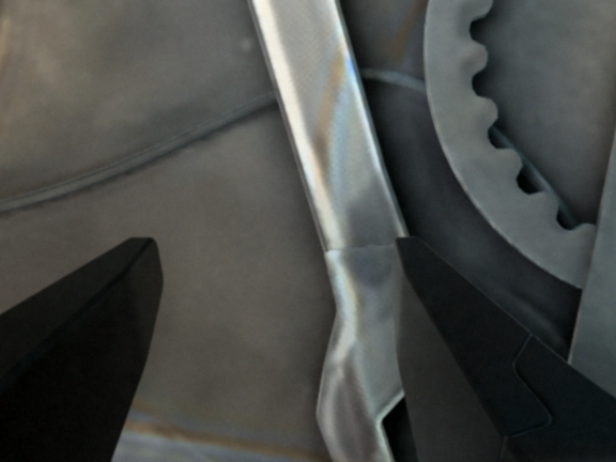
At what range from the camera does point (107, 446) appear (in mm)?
84

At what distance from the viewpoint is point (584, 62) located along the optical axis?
132 millimetres

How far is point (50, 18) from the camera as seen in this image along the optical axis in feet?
0.458

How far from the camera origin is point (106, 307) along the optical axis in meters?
0.081

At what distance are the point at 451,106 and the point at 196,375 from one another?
8.7 centimetres

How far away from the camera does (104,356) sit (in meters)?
0.082

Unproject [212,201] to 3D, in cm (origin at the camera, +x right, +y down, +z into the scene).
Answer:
(-2.3, -0.7, 13.9)

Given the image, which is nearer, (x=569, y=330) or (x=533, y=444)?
(x=533, y=444)

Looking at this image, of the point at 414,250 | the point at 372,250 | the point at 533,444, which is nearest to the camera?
the point at 533,444

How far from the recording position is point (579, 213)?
0.437 feet

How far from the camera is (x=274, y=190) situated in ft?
0.451

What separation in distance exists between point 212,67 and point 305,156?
0.032m

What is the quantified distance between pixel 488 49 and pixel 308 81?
0.043m

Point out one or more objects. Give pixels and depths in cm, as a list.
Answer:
- toothed metal ring (450, 17): 12.9 cm

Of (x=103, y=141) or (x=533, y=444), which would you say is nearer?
(x=533, y=444)

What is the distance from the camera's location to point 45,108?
140mm

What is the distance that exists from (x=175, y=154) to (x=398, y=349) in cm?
7.5

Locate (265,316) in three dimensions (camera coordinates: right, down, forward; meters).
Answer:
(-0.010, 0.020, 0.139)
